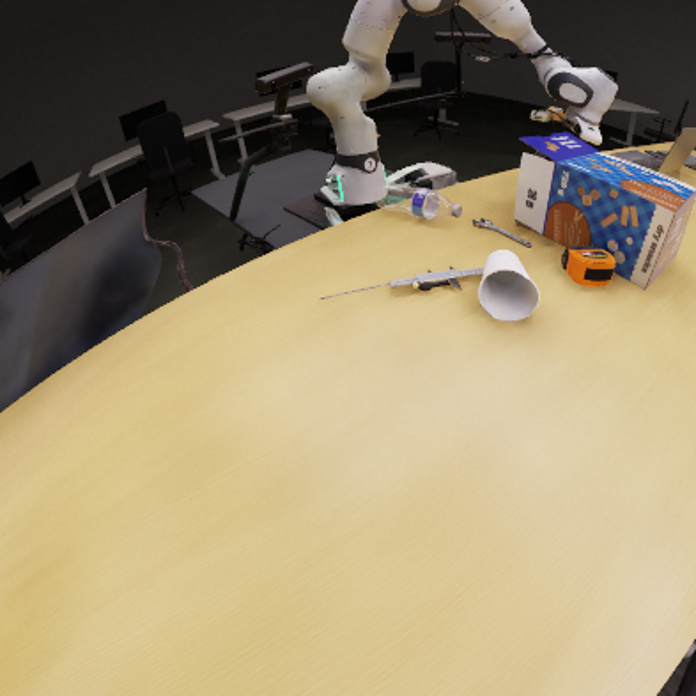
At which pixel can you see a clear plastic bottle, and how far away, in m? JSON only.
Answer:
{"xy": [420, 204], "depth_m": 0.842}

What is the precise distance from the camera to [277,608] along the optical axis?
0.34 meters

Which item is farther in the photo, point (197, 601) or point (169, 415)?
point (169, 415)

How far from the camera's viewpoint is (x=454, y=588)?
1.075 ft

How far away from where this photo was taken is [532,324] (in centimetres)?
58.3

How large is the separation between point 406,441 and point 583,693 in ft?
1.05

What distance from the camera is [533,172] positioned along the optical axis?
2.288 feet

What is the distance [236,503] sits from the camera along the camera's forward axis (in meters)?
0.43

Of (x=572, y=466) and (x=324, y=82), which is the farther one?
(x=324, y=82)

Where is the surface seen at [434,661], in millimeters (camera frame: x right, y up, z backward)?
(67, -261, -280)

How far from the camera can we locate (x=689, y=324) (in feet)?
1.80

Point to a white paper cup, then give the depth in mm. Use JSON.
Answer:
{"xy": [509, 278], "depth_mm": 661}

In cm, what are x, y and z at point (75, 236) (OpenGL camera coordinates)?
(-48.1, 21.2, -63.2)

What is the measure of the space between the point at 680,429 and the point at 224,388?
610mm

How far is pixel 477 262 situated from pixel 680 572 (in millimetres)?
587

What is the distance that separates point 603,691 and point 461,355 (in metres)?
0.43

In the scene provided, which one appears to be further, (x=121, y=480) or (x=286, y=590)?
(x=121, y=480)

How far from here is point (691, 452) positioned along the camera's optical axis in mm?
380

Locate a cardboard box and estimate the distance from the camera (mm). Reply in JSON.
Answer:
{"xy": [564, 190], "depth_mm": 668}

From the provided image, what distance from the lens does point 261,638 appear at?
31.6 centimetres
